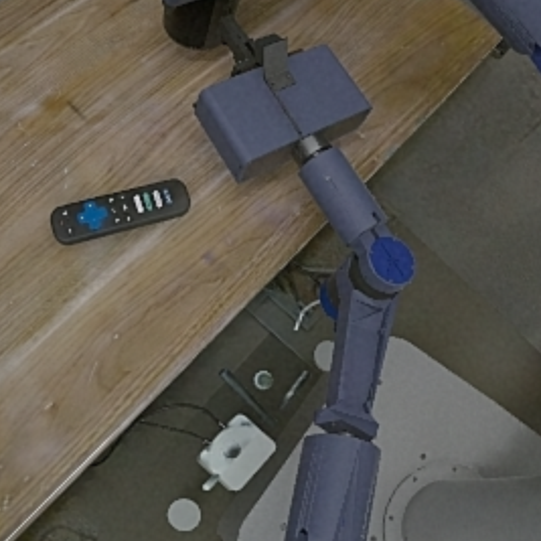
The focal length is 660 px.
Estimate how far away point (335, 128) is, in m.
0.634
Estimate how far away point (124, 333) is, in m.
0.589
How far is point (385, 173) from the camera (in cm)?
168.3
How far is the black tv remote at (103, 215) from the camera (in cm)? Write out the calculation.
Physical span ≈ 13.9 cm
Edge pixels: (52, 228), (188, 195)
Apparent span = √((188 − 52)² + (228 − 195)²) = 140 px
Depth = focal length × physical span ÷ apparent span = 660 × 13.9 ÷ 140 = 65.5 cm
